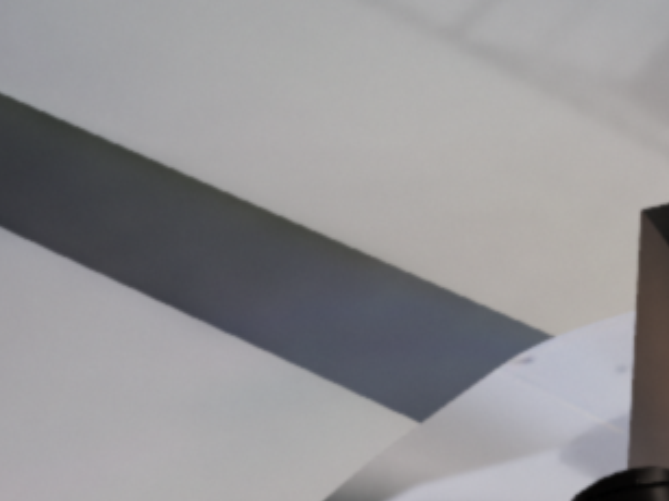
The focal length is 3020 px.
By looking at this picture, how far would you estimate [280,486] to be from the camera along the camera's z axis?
3747mm

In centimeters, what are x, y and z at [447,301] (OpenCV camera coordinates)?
(15.1, 6.8, 403.0)

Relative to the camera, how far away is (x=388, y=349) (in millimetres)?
3952

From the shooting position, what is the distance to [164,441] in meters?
3.821

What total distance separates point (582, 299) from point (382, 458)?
1407 millimetres

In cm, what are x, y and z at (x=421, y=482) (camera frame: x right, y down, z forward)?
(7.6, 20.2, 263.2)

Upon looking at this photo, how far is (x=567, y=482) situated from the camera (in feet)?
8.619

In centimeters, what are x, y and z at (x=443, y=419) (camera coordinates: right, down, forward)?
(9.7, 15.1, 269.8)

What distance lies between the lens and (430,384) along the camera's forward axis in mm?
3894

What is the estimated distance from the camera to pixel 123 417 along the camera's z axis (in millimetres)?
3860

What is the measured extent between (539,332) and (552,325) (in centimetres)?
2.4

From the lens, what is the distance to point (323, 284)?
4.066m

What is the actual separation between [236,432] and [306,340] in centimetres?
19.8

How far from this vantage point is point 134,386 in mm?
3907

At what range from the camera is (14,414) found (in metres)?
3.868
